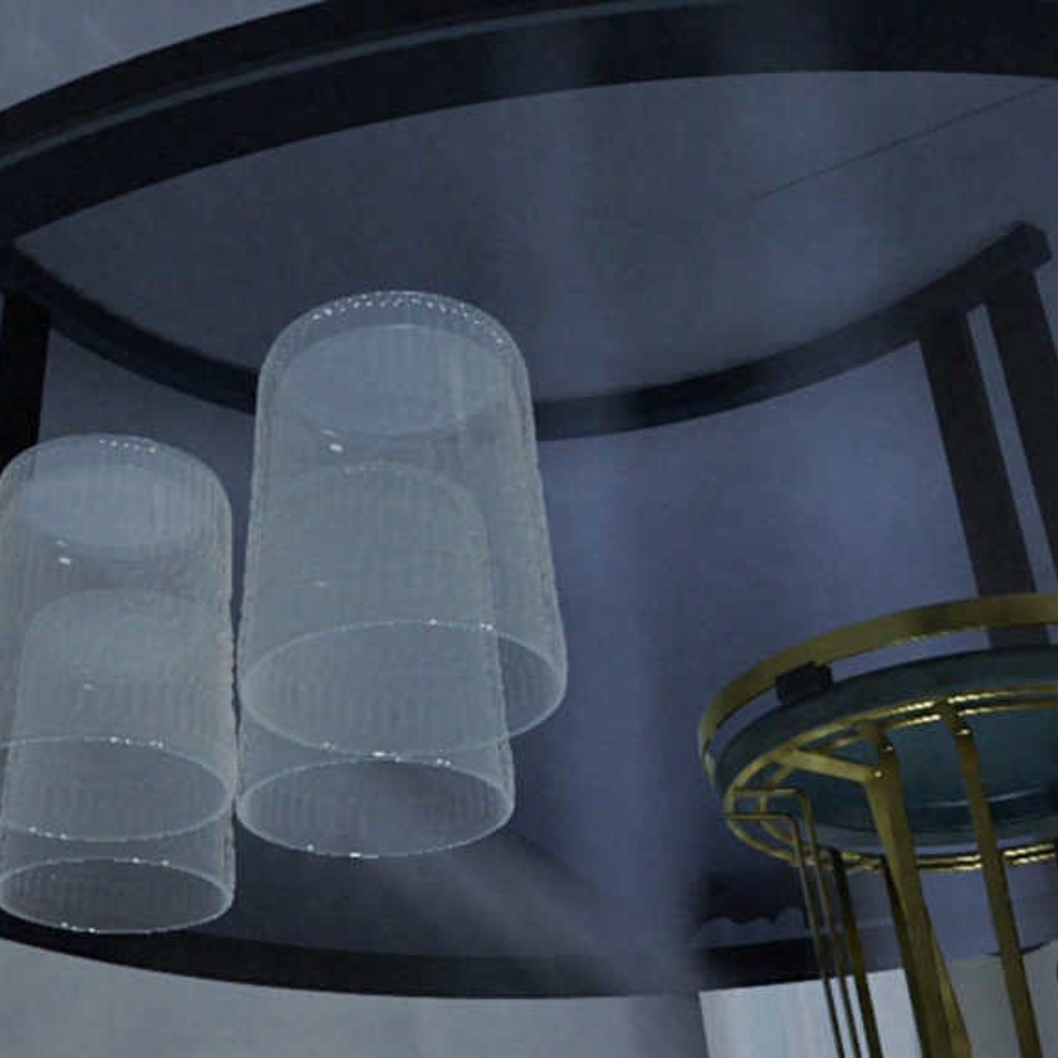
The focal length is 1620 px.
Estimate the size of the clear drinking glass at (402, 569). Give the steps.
Physical size ~ 11.9 cm
Opposite edges: (402, 292), (402, 756)
Size in the image = 756 - 292 = 464 px
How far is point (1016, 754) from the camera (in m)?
0.639
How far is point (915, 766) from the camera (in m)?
0.650
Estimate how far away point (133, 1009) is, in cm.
130.0
